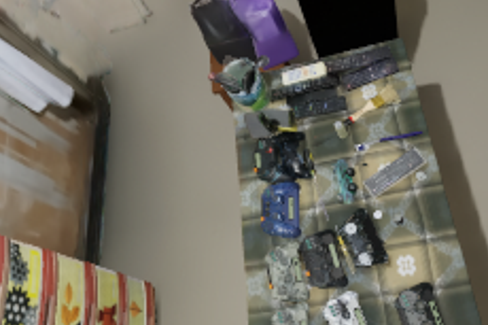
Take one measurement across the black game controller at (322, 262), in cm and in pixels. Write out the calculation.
Real span ≈ 14.1 cm
Edge pixels: (316, 233), (329, 288)
Span in the image = √((329 − 316)² + (288 − 233)²) = 57 px
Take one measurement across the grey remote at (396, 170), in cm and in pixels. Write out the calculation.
Real span ≈ 17.2 cm
Edge pixels: (367, 190), (420, 155)
Span in the image = √((420 − 367)² + (190 − 155)²) = 64 px
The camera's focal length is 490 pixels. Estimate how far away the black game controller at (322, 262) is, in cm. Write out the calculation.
Depth = focal length × real span / span in the image = 490 × 14.1 / 57 = 121.2 cm
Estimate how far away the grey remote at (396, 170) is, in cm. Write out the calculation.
Depth = focal length × real span / span in the image = 490 × 17.2 / 64 = 131.7 cm
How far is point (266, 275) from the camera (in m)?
1.348
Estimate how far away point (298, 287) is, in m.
1.274
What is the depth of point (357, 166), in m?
1.400
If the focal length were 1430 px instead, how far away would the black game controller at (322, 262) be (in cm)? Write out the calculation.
Depth = focal length × real span / span in the image = 1430 × 14.1 / 57 = 353.7 cm
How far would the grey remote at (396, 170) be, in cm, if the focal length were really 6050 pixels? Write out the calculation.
Depth = focal length × real span / span in the image = 6050 × 17.2 / 64 = 1625.9 cm
